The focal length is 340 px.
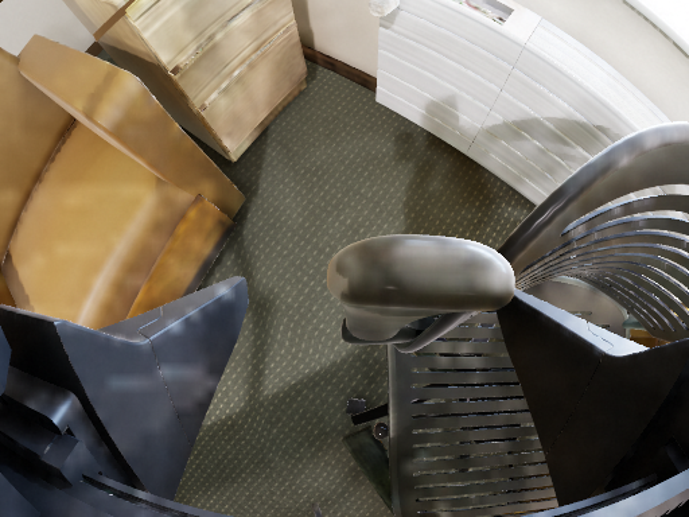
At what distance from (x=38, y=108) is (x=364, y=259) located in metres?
1.071

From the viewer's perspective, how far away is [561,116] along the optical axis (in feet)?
1.745

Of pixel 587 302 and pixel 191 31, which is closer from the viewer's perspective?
pixel 587 302

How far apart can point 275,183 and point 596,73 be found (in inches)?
37.19

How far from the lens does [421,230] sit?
1.012 m

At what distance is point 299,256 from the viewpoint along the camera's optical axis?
3.348 ft

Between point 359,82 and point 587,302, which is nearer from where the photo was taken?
point 587,302

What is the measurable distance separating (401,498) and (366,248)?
0.545 m

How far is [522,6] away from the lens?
1.567 feet

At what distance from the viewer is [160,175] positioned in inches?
23.91

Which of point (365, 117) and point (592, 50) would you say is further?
point (365, 117)

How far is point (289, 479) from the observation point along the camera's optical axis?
89.5 cm

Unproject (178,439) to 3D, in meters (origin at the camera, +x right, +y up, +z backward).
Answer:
(-0.041, -0.045, -0.068)

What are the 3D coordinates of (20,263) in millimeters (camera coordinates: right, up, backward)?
(-922, -13, -648)

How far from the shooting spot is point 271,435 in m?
0.926

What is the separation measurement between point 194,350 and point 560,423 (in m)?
0.096

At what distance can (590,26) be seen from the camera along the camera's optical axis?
0.410 meters
